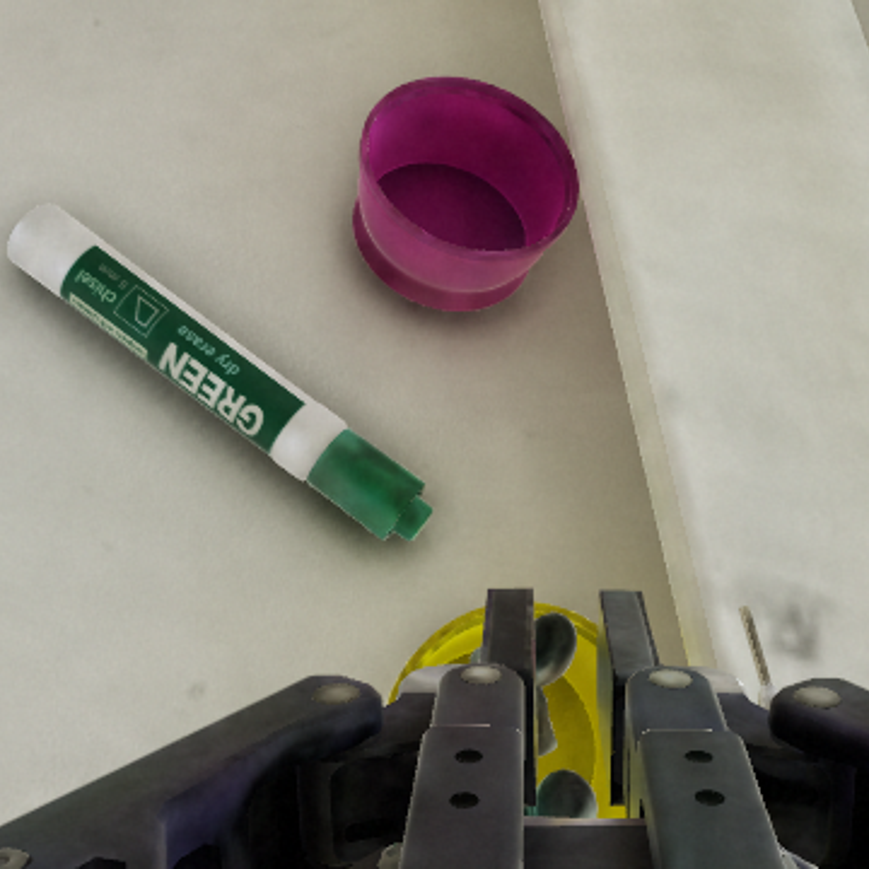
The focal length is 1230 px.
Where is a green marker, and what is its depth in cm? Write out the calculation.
Location: (257, 404)
Opposite edges: (19, 223), (323, 451)
Size in the image = √((323 - 19)² + (451 - 223)²) = 380 px
Physical size ≈ 9.1 cm
Depth = focal length · physical size / size in the image = 1230 · 9.1 / 380 = 29.5 cm
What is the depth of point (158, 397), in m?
0.307
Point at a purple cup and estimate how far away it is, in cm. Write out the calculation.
Location: (445, 206)
Opposite edges: (454, 310), (478, 79)
Size in the image = √((478 - 454)² + (310 - 79)²) = 232 px
Physical size ≈ 6.4 cm
Depth = focal length · physical size / size in the image = 1230 · 6.4 / 232 = 33.9 cm
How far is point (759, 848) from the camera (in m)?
0.117
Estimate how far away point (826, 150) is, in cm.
31.4
